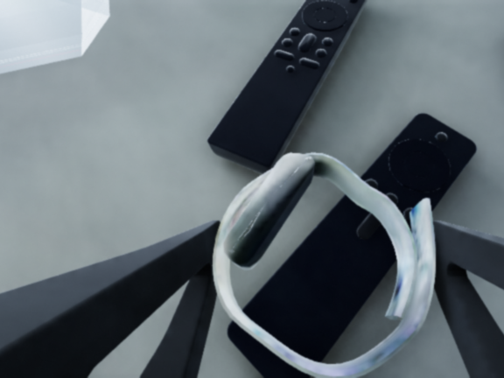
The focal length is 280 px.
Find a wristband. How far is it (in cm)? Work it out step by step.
Pixel: (247, 235)
Endpoints: (220, 222), (427, 312)
Size in the image = √((427 - 220)² + (312 - 222)²) = 226 px
Physical size ≈ 6.6 cm
Depth = focal length × physical size / size in the image = 280 × 6.6 / 226 = 8.2 cm
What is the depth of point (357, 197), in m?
0.102
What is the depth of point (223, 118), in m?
0.155
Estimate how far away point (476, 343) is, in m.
0.070
